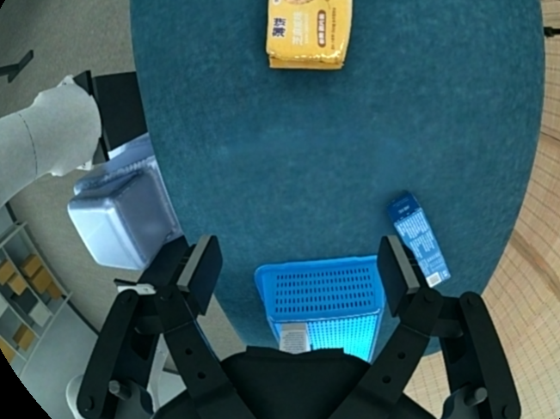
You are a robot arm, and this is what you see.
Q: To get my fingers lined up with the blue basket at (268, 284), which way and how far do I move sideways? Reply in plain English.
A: 0.063 m to the left to line up with the blue basket at (268, 284).
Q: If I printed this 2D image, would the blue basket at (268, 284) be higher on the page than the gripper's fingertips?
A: No.
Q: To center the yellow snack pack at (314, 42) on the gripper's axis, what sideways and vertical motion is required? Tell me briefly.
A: Shift 0.013 m to the right and 0.119 m up.
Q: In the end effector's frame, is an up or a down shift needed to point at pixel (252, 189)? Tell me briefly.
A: The gripper should go down.
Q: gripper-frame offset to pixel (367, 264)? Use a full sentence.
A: It's 0.119 m to the right, 0.238 m down and 0.213 m forward.
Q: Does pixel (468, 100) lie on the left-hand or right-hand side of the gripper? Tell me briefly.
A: Right for pixel (468, 100).
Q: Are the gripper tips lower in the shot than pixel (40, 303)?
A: No.
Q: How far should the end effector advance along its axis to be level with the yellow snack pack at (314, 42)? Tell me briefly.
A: About 0.172 m.
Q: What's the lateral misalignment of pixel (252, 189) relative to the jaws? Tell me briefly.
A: Looks like 0.077 m to the left.
